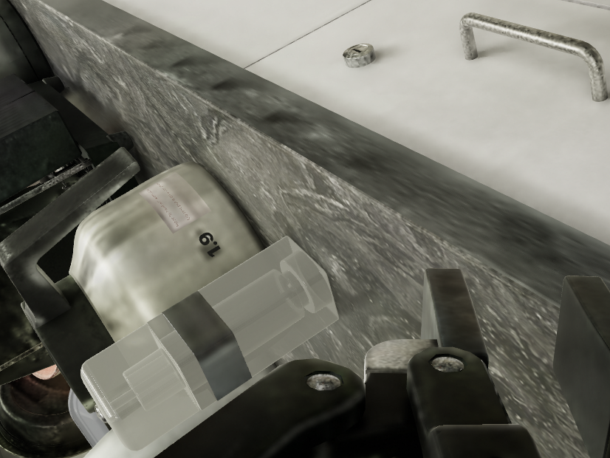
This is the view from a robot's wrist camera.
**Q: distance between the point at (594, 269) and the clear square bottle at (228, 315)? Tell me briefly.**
I'd say 0.252m.

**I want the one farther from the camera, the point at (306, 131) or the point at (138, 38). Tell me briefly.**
the point at (138, 38)

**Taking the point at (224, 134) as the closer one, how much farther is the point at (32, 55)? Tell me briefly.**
0.490m behind.

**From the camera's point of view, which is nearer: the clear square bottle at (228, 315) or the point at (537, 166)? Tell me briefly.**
The point at (537, 166) is the nearer one.

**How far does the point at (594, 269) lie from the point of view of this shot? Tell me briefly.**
Around 0.316m.

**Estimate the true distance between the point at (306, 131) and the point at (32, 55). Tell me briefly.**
Roughly 0.678m in a straight line.

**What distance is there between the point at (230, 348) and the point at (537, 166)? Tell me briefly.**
About 0.213m.

